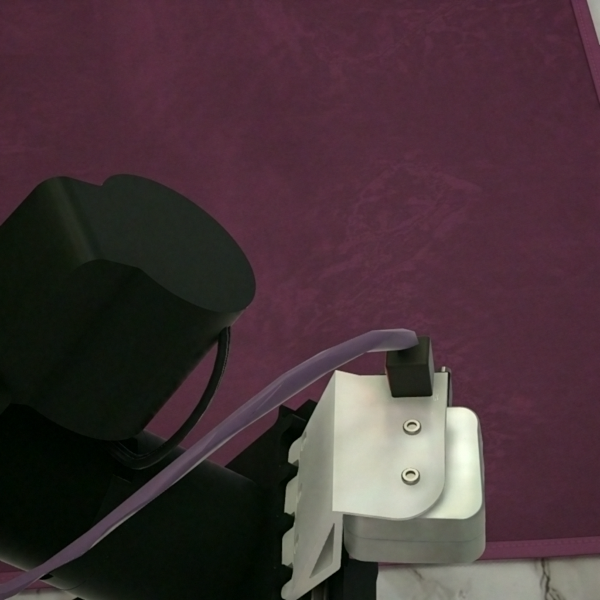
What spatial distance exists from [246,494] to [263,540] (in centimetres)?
1.7

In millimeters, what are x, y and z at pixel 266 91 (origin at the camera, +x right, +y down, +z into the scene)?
(-16, -101, 1043)

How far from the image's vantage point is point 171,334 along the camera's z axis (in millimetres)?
620

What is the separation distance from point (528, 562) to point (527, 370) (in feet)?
0.33

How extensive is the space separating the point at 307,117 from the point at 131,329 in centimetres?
42.7

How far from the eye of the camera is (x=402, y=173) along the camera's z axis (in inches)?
39.64

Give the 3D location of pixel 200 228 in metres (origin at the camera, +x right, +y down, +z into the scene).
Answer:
(-0.030, -0.021, 0.650)

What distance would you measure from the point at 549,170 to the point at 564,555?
0.22 meters

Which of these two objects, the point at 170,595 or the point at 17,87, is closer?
the point at 170,595

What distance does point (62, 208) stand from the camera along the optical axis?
0.61 meters

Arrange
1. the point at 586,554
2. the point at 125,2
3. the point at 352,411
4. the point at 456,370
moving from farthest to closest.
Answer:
the point at 125,2 > the point at 456,370 > the point at 586,554 > the point at 352,411

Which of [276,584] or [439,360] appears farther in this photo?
[439,360]

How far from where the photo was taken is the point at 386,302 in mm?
951

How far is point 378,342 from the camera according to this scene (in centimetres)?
61.4

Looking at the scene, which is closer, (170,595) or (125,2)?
(170,595)

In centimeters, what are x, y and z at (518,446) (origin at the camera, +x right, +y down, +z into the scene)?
(9.1, 6.1, 89.8)

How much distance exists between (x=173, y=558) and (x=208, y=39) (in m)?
0.45

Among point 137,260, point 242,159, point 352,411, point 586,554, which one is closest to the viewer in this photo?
point 137,260

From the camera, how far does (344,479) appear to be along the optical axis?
63.8 centimetres

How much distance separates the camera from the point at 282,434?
2.327 ft

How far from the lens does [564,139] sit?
1025 mm

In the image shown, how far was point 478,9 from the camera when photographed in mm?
1089

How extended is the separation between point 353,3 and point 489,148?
122 millimetres
